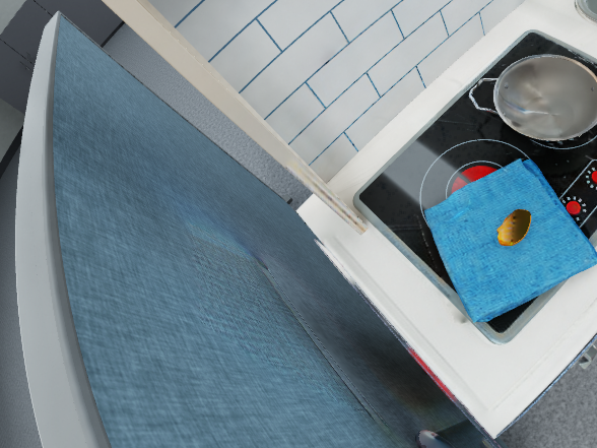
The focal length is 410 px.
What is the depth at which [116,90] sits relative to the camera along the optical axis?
1.874ft

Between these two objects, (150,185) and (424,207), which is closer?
(424,207)

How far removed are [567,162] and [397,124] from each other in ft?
0.56

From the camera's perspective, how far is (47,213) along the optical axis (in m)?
0.20

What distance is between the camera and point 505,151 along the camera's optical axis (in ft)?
1.04

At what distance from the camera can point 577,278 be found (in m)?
0.25

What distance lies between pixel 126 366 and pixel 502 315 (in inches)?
9.94

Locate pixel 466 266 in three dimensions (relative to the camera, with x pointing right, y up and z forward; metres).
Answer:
(0.129, -0.033, 0.293)

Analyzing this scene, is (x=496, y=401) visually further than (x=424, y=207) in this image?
No

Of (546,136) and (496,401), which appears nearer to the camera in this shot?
(496,401)

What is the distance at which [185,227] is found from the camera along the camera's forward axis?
0.39 m

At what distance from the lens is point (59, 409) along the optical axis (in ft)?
0.44

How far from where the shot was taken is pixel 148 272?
10.20 inches

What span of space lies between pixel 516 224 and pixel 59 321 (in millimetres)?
302

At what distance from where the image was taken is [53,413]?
13.6 centimetres

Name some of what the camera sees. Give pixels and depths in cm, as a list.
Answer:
- blue cloth (460, 222): 30.7 cm
- silver metal pan (536, 112): 31.2 cm

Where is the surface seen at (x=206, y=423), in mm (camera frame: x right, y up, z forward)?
(-48, -96, 180)

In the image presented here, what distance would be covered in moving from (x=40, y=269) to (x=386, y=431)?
0.31 metres
